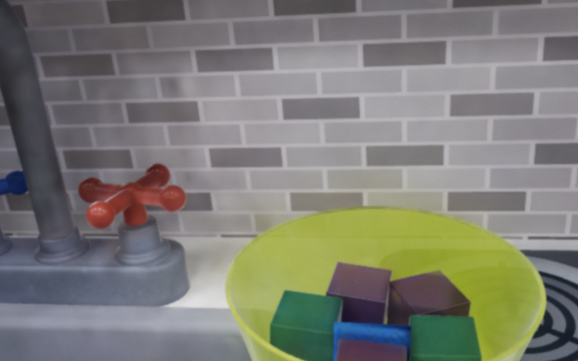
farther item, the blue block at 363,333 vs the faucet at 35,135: the faucet
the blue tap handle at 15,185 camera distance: 34 cm
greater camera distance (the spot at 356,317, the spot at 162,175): the spot at 162,175
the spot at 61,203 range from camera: 32 cm
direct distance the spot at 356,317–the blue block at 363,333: 3 cm
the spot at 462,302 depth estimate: 25 cm
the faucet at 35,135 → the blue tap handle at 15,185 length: 5 cm
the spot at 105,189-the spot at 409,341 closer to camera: the spot at 409,341
